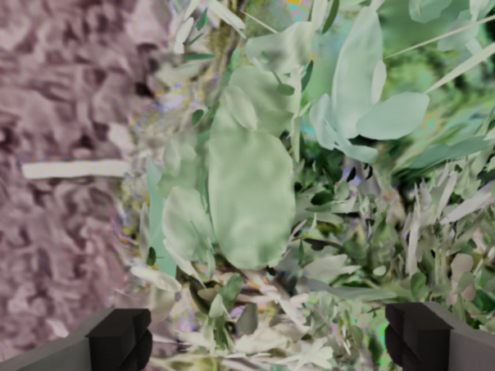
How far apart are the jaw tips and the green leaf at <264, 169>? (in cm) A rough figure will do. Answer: Around 10 cm to the green leaf at <264, 169>.
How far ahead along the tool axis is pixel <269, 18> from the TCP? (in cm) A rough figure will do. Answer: Pixel <269, 18>: 13 cm.
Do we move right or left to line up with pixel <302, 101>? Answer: Going by the photo, right.
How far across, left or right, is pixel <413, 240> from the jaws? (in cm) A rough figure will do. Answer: Best guess: 11 cm right.
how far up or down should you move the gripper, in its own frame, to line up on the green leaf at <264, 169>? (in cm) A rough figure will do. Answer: Move the gripper 5 cm up.
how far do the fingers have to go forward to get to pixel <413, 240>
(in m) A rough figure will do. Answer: That'd be 0.11 m.
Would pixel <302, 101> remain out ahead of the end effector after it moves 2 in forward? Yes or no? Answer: Yes.
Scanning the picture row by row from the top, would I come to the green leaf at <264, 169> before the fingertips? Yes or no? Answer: Yes.
